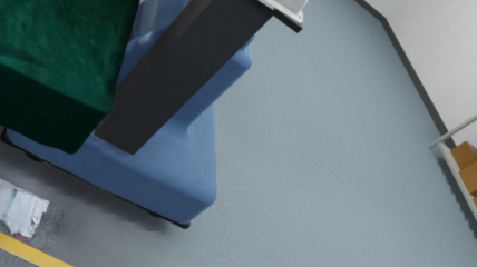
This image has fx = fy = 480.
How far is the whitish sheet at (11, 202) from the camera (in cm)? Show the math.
Actual size ≈ 10.7 cm
Edges: (3, 221), (18, 188)
Size in the image = √((18 - 3)² + (221 - 188)²) = 36 px
Depth = focal length · actual size / size in the image = 480 · 10.7 / 36 = 142.7 cm
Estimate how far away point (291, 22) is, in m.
1.146
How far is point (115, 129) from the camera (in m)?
1.413
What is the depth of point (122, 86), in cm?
144.3
